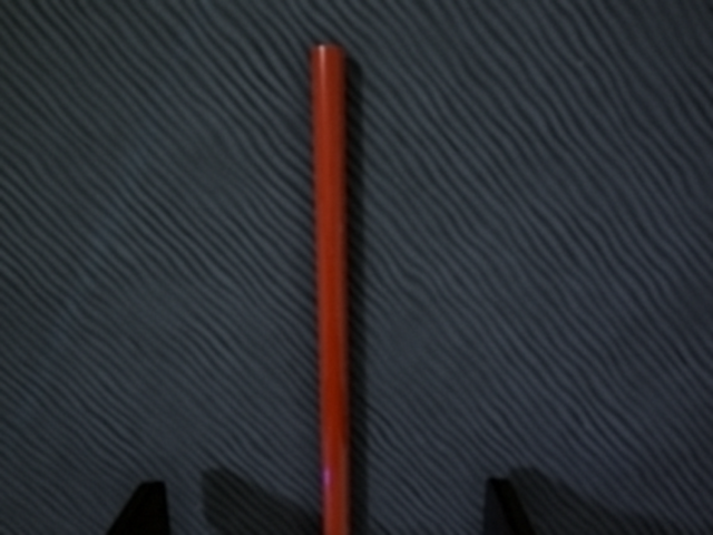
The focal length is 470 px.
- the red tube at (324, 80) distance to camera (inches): 4.2
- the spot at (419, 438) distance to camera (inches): 5.4
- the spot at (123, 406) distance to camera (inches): 5.3
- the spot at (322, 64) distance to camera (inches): 4.2
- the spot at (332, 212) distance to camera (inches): 4.5
